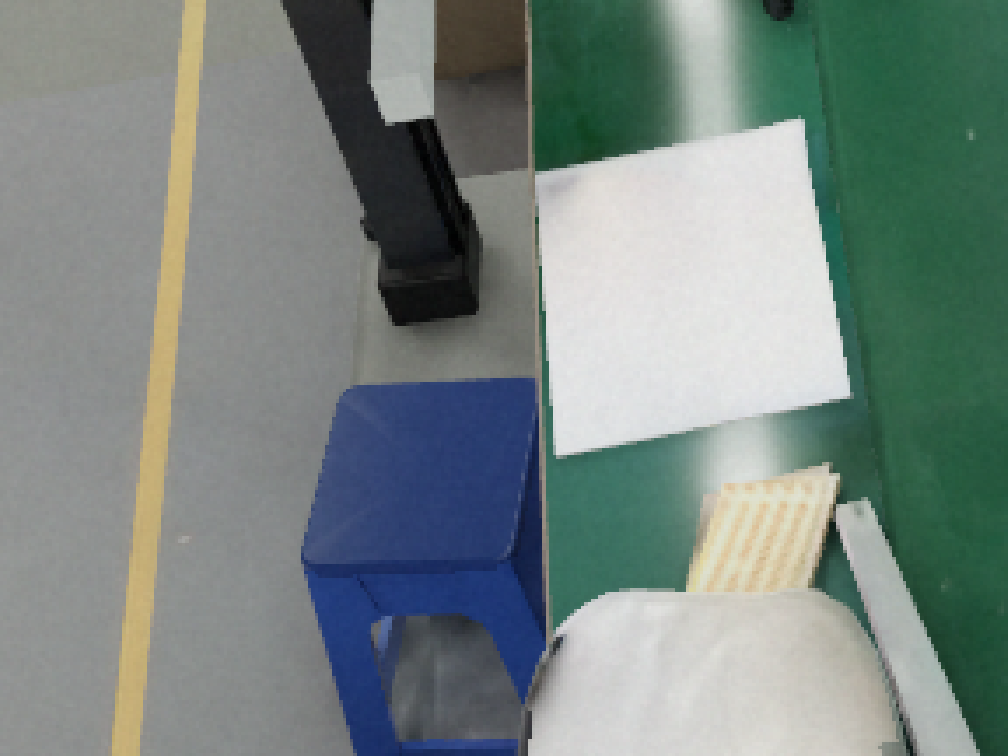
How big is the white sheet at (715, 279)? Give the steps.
Real size ~ 31.7 cm
Edge pixels: (546, 314), (825, 258)
Apparent size = sqrt((825 - 546)**2 + (314 - 258)**2) = 285 px
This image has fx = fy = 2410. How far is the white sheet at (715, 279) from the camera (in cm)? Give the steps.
Depth = focal length * real size / apparent size = 2410 * 31.7 / 285 = 268.1 cm
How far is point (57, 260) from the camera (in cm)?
397.1
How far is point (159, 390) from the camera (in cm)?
375.0
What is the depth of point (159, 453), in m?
3.67
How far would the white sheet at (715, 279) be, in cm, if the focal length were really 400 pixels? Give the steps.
Depth = focal length * real size / apparent size = 400 * 31.7 / 285 = 44.5 cm
